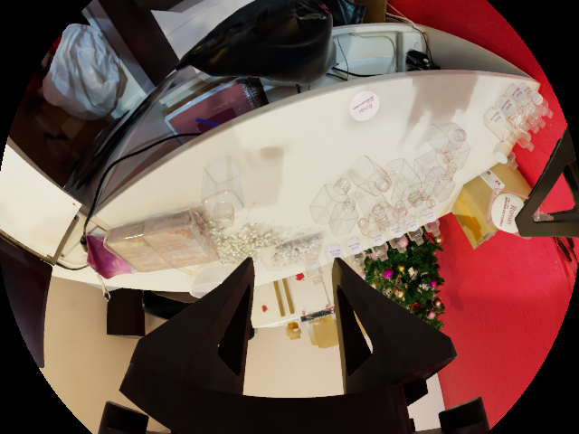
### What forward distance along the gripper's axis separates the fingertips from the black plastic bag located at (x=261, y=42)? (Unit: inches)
8.8 in

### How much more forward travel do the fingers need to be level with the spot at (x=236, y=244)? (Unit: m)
0.134 m

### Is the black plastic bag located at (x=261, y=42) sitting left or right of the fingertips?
Left

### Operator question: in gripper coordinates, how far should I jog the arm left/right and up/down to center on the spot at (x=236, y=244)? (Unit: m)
0.077 m to the left and 0.096 m down

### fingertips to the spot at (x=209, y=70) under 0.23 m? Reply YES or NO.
NO

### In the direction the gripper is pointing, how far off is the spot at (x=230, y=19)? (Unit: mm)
242 mm

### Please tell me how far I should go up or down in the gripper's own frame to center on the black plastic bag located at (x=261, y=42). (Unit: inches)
7.2 in up

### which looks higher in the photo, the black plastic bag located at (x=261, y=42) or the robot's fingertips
The black plastic bag located at (x=261, y=42)

